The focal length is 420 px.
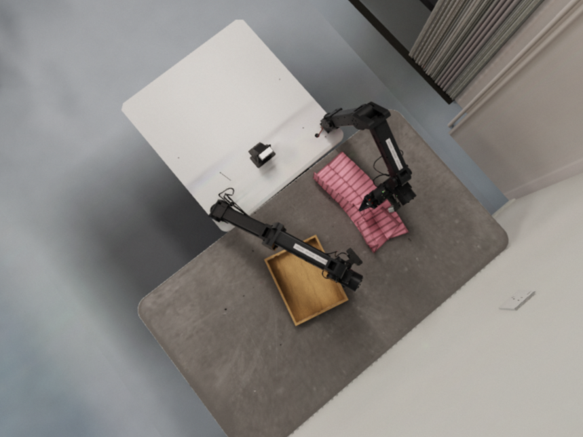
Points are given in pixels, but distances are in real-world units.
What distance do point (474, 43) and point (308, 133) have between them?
1.106m

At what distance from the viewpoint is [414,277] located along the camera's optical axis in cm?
170.3

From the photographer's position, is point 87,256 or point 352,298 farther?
point 87,256

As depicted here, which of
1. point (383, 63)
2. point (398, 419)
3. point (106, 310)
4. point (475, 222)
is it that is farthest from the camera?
point (383, 63)

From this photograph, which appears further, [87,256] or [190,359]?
[87,256]

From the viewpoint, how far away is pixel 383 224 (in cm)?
172.5

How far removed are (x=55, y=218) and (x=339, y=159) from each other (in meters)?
1.756

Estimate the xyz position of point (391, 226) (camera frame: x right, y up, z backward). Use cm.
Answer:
(41.2, -3.3, -172.5)

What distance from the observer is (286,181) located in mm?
1756

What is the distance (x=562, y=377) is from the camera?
0.772 m

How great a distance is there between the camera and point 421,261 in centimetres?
171.6

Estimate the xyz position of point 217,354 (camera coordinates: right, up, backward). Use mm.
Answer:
(-291, -535, -1621)

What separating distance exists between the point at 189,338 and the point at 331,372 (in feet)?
1.888

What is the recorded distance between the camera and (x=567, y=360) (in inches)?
31.71

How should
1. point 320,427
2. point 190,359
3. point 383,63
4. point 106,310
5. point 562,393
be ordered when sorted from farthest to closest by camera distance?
point 383,63 > point 106,310 > point 190,359 > point 320,427 > point 562,393

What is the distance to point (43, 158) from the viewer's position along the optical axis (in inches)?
98.79

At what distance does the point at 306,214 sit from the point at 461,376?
88.2cm

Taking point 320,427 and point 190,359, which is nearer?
point 320,427

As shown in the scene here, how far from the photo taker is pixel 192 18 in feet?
8.896

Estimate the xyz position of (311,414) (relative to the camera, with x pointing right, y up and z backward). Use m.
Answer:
(0.076, -0.755, -1.593)

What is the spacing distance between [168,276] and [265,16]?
1762 millimetres

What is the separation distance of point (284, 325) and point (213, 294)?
1.009 feet

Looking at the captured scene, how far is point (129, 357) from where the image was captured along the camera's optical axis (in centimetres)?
231.6
